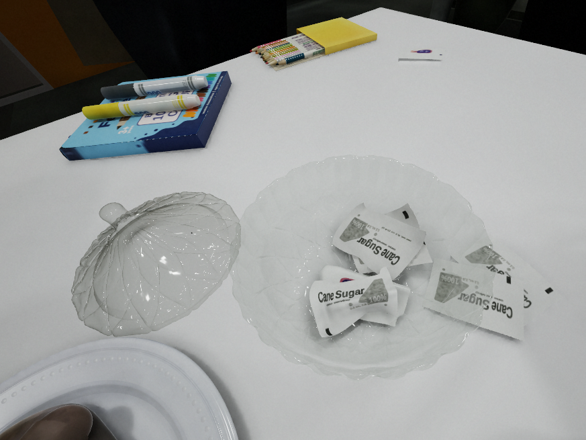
Measured across, the flat white sachet near (362, 228) comes to 4 centimeters.
Weighing the creased white sachet near (345, 308) against the yellow marker near (142, 107) for camera distance, the nearer is the creased white sachet.
The longest visible dimension of the flat white sachet near (362, 228) is 5 centimeters.
The 3D distance between the yellow marker near (142, 107) and the creased white sachet near (345, 308) comes to 33 centimeters.
Seen from the camera, the flat white sachet near (362, 228) lies at a depth of 16 centimeters.
